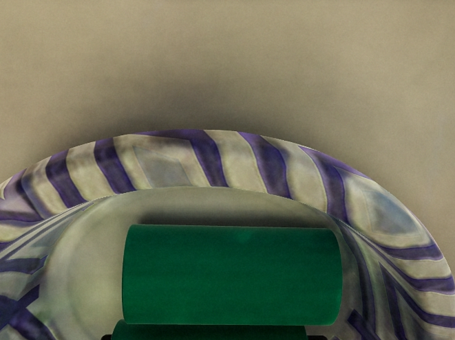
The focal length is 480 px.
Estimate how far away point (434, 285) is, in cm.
11.9
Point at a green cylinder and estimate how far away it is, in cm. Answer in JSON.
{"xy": [272, 258], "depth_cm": 13.3}
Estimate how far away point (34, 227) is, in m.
0.110
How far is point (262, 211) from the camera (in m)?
0.148
